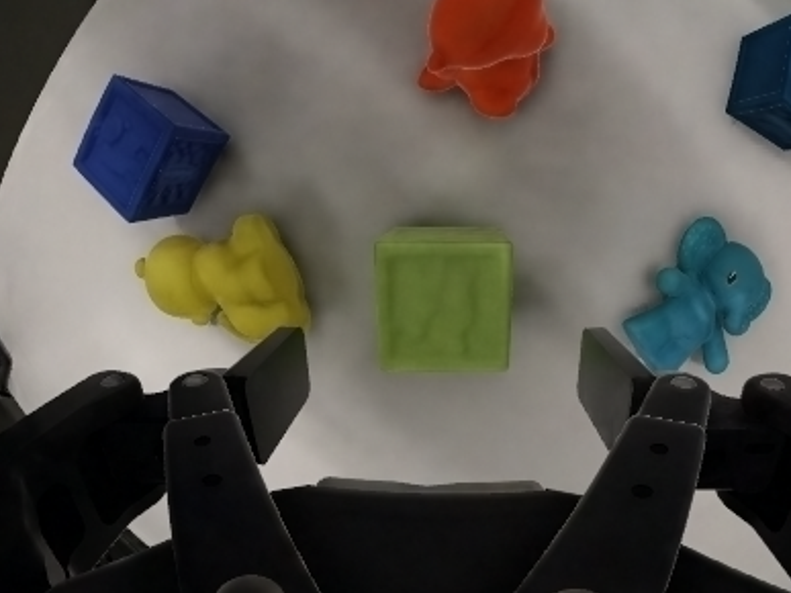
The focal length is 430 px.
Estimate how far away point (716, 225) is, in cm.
20.7
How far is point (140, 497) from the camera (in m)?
0.060
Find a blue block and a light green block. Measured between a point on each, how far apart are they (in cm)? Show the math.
Blue block: at (166, 150), depth ≈ 16.0 cm
Light green block: at (422, 330), depth ≈ 17.0 cm
Difference in the image plane ≈ 13.7 cm
Depth difference = 17.0 - 16.0 = 1.0 cm
Total distance = √(difference in the image plane² + depth difference²) = √(13.7² + 1.0²) = 13.7 cm
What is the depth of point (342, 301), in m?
0.224
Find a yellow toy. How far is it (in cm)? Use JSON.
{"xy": [266, 270], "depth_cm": 19.2}
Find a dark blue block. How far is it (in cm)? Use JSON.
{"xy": [785, 78], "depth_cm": 15.5}
